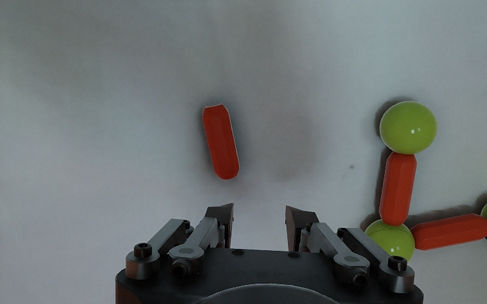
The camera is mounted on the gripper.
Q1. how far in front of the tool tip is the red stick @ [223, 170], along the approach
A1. about 3 cm

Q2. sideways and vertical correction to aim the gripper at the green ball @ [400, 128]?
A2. right by 9 cm, up by 5 cm

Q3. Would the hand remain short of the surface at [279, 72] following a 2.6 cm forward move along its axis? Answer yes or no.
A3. yes

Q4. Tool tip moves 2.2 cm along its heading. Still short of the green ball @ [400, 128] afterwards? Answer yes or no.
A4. no

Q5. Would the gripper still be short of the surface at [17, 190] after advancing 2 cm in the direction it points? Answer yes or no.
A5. yes

